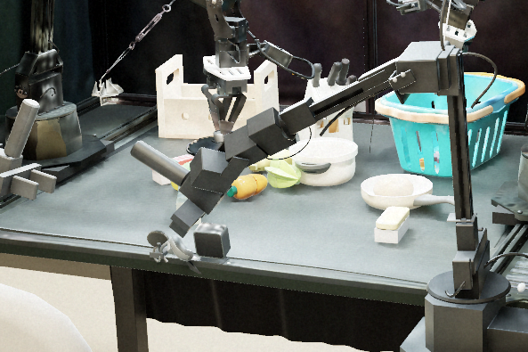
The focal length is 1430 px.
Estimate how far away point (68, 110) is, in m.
2.514
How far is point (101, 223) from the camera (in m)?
2.268
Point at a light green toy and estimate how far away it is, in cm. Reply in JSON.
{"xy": [294, 175], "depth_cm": 237.9}
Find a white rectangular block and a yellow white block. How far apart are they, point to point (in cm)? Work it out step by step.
White rectangular block: pixel (378, 238), depth ≈ 214.5 cm
Yellow white block: pixel (393, 216), depth ≈ 215.8 cm
Gap in the image plane ≈ 3.8 cm
Depth gap = 215.8 - 214.5 = 1.3 cm
Straight-line distance = sqrt(gap in the image plane^2 + depth gap^2) = sqrt(3.8^2 + 1.3^2) = 4.0 cm
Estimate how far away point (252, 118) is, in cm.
173.6
